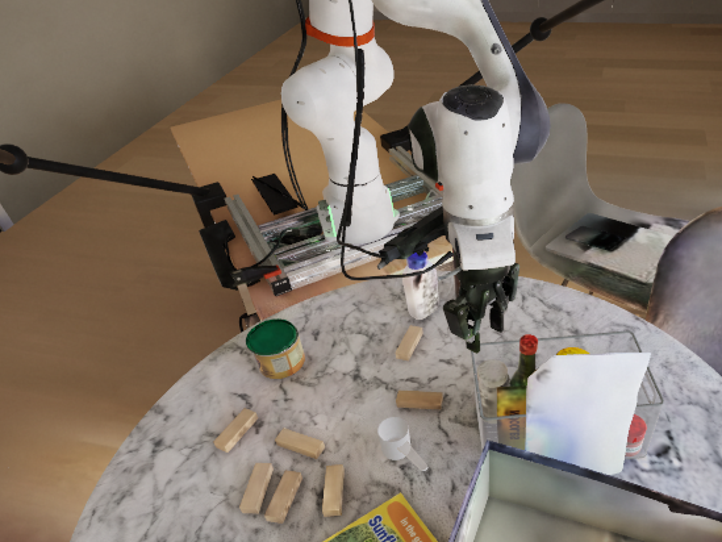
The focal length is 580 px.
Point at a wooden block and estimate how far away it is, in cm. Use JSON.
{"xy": [287, 480], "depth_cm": 85.7}
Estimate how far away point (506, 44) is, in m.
0.752
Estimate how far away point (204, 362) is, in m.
1.075
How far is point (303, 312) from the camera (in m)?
1.165
